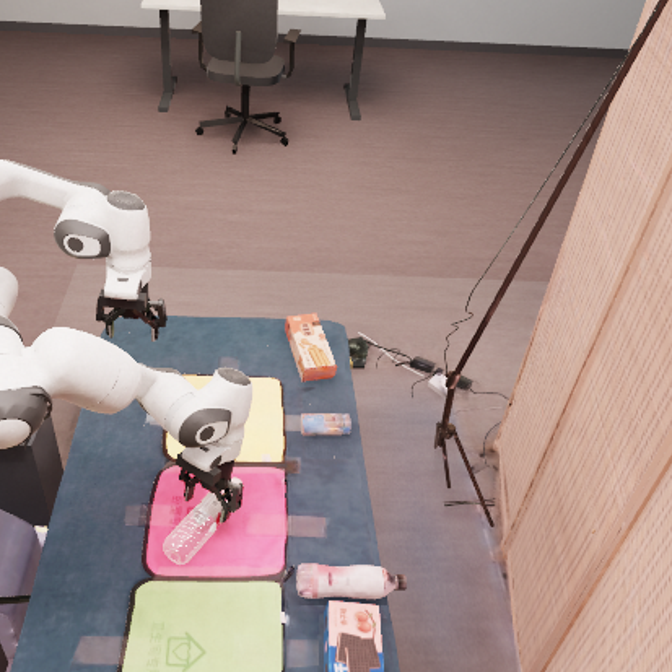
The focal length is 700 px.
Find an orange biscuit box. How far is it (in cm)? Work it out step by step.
Position in the image: (313, 355)
Opposite edges: (293, 352), (326, 341)
Apparent size = sqrt((326 - 293)^2 + (352 - 341)^2) = 35 px
Real size: about 9.9 cm
Depth = focal length * real size / apparent size = 700 * 9.9 / 35 = 198.0 cm
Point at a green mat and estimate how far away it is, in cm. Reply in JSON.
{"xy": [176, 635], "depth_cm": 131.5}
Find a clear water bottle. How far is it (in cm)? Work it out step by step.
Position in the image: (209, 523)
Opposite edges: (183, 519), (206, 539)
Apparent size = sqrt((206 - 183)^2 + (539 - 519)^2) = 30 px
Real size: about 6.4 cm
Depth = focal length * real size / apparent size = 700 * 6.4 / 30 = 149.3 cm
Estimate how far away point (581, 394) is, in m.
1.788
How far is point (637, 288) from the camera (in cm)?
153.3
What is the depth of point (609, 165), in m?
1.811
